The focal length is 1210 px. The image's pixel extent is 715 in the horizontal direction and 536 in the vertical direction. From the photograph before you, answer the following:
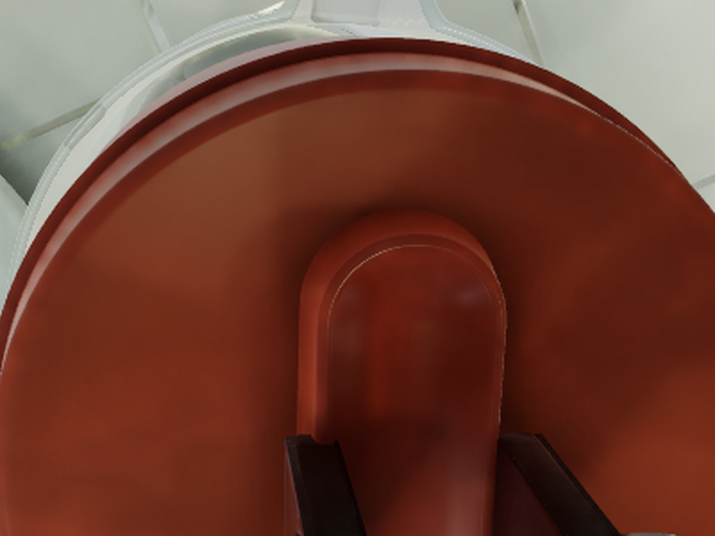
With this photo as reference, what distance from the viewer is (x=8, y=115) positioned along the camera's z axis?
402mm

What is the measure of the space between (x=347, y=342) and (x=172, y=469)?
34 mm

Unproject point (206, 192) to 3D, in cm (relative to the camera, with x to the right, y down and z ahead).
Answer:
(-2.0, -1.0, 16.3)

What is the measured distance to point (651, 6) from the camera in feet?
1.380

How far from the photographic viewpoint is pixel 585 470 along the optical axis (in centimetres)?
18.1

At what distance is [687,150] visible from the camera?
17.09 inches

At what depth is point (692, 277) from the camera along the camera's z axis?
0.176m

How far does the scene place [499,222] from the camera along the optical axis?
170 millimetres

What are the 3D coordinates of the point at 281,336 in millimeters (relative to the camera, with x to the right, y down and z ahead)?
(-11, 10, 170)

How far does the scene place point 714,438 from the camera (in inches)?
7.19

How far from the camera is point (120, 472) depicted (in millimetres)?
171

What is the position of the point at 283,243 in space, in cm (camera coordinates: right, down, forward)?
(-1.0, -0.3, 16.6)

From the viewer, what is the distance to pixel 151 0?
15.74 inches
